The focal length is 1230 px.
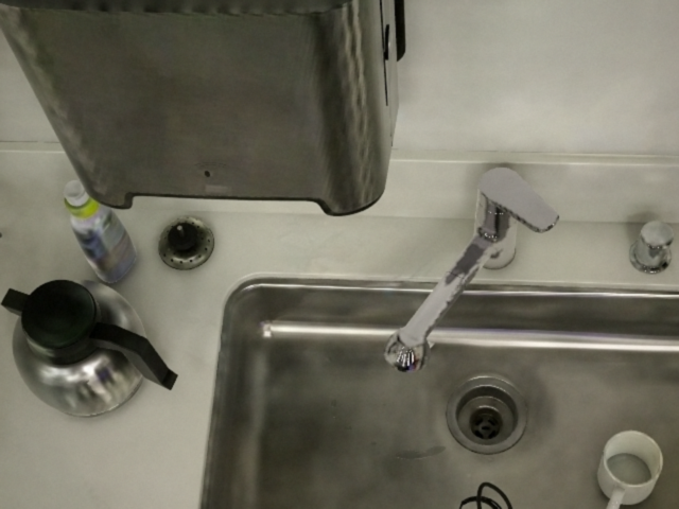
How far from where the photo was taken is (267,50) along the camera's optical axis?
3.470ft

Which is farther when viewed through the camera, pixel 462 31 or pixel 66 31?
pixel 462 31

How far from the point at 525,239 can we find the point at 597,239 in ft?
0.321

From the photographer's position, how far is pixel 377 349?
1782 millimetres

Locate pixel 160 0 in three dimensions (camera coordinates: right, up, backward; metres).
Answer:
(-0.148, 0.210, -1.018)

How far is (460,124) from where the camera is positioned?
1528mm

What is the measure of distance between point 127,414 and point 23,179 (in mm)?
360

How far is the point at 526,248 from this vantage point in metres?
1.683

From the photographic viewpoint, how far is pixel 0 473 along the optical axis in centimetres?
159.1

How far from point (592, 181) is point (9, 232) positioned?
0.817 metres

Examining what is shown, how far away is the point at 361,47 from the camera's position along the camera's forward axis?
107.4 centimetres

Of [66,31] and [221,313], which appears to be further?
[221,313]

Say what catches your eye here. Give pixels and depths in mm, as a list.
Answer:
- white mug (629, 467): 1672 mm
- dish soap bottle (114, 252): 1645 mm
- sink strainer plug (180, 233): 1684 mm
- steel coffee pot (105, 387): 1536 mm

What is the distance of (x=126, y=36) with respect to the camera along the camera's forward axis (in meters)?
1.053

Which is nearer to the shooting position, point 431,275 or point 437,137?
point 437,137

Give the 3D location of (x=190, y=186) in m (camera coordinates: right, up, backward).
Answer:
(-0.156, 0.072, -1.285)

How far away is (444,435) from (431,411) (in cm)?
3.8

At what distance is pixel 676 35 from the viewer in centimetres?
133.9
